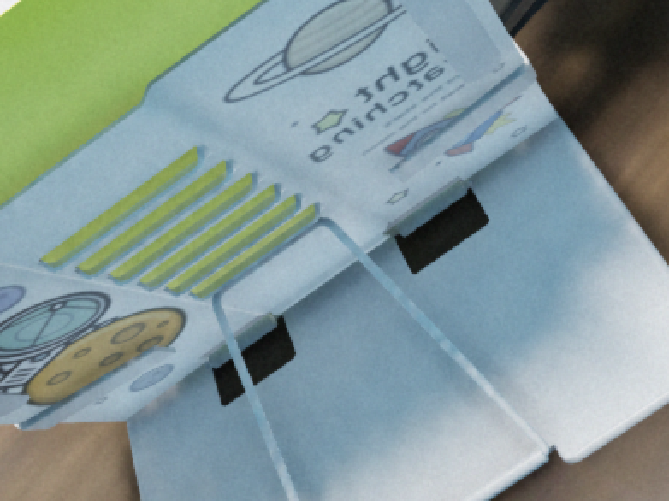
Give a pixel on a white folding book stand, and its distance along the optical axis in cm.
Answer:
(568,308), 36.5 cm

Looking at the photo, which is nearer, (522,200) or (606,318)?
(606,318)

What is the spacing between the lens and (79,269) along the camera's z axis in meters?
0.31

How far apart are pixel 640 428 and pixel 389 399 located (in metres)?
0.10

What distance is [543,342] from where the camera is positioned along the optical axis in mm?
364

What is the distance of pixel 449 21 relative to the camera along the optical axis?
29.3 cm

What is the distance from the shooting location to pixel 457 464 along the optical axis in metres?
0.36

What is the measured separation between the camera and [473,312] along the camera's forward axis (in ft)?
1.27

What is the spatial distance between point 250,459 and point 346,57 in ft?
0.59

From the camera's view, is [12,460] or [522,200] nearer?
[522,200]

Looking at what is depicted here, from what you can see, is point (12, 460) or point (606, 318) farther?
point (12, 460)

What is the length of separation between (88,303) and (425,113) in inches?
4.56

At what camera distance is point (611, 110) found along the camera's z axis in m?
0.40

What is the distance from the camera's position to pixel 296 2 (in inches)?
9.85

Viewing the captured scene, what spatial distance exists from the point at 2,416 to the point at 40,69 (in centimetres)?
18.4

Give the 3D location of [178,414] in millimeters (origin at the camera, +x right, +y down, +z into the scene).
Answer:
(-60, 64, 444)

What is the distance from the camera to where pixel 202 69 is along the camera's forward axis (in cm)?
25.5

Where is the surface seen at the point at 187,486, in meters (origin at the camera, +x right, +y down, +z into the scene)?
(-0.053, 0.088, 0.420)
